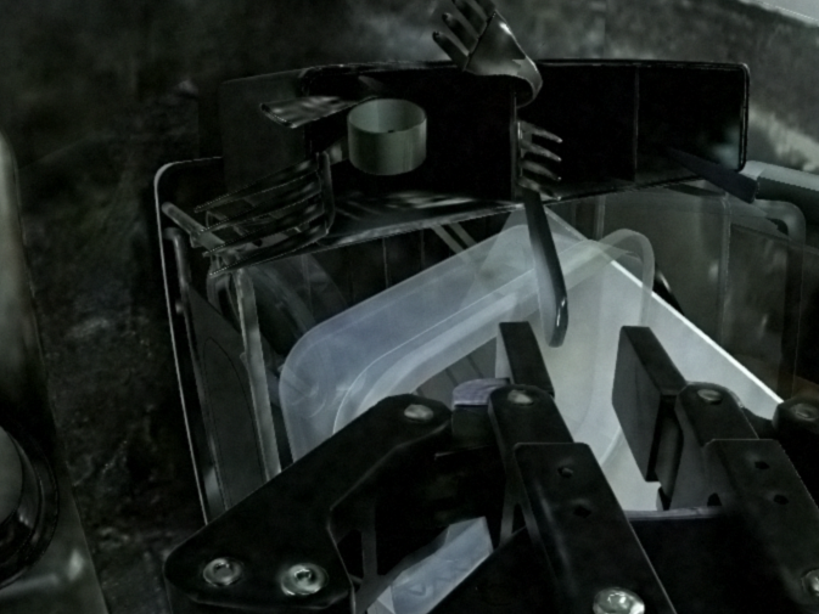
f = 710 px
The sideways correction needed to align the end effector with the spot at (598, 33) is 8.4 cm right.
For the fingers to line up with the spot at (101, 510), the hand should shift 23.9 cm left.
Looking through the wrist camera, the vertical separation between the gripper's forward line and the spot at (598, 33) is 9.1 cm up.
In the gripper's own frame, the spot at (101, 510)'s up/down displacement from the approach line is 17.5 cm down.
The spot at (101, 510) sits 37.7 cm from the camera.
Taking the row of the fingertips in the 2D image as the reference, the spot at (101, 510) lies below it.
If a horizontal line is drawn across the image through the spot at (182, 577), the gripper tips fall above it.
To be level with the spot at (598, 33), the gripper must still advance 37.0 cm.
